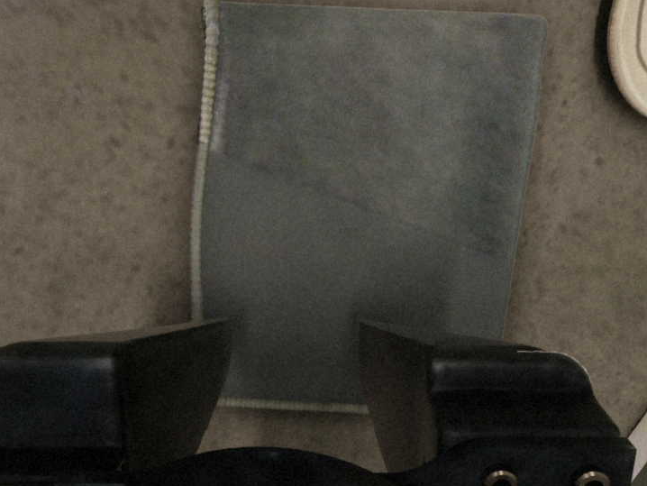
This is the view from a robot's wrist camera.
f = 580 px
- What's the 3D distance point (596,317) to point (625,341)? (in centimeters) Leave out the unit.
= 2.5
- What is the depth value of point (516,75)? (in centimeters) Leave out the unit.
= 21.0
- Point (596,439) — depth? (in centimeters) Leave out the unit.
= 9.0
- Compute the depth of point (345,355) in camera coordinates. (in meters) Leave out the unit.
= 0.233
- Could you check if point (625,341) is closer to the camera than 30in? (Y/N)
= Y.
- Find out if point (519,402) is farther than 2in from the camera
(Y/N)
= Y.
